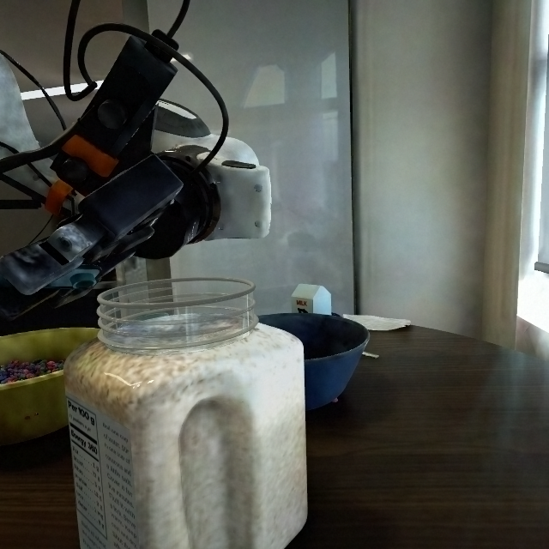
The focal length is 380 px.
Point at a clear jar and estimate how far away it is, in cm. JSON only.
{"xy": [219, 454], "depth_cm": 18.6}
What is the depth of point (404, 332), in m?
0.613
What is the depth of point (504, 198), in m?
1.483
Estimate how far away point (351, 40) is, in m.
1.652
